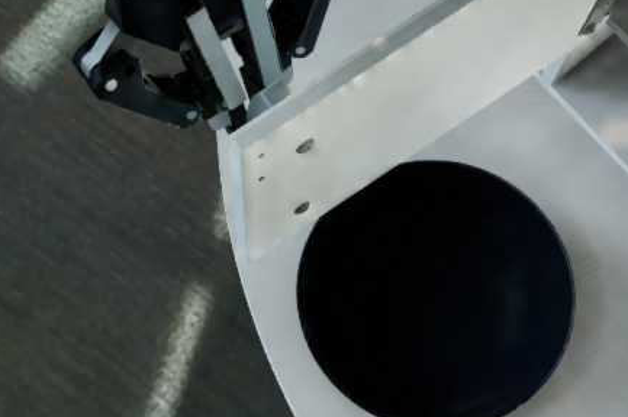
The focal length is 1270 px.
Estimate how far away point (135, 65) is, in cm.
53.5
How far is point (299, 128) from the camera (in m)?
0.522
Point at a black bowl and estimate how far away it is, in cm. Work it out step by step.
Location: (434, 255)
Opposite edges: (325, 374), (552, 223)
Span in pixels = √((552 - 325)² + (374 - 223)²) = 273 px
Real span ≈ 17.2 cm
Depth = focal length × real span / span in pixels = 1270 × 17.2 / 273 = 80.0 cm
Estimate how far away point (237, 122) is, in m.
0.594
